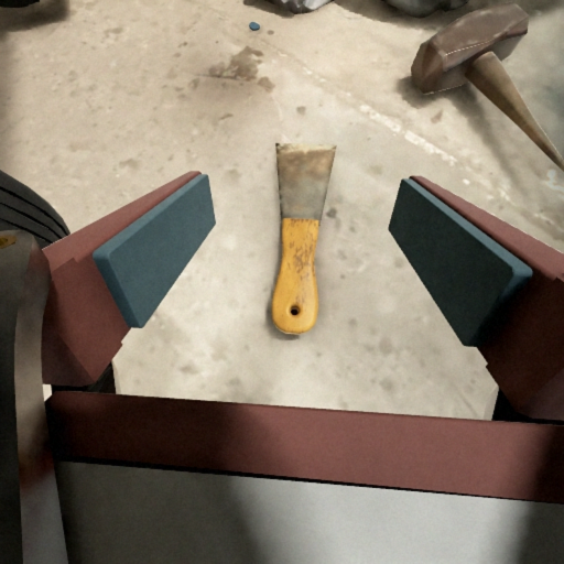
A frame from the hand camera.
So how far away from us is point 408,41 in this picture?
roughly 27.8 centimetres

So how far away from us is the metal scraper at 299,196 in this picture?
roughly 23.2 centimetres

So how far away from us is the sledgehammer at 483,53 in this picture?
roughly 22.9 centimetres

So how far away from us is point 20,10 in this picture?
roughly 31.7 centimetres

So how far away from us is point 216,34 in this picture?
roughly 29.3 centimetres

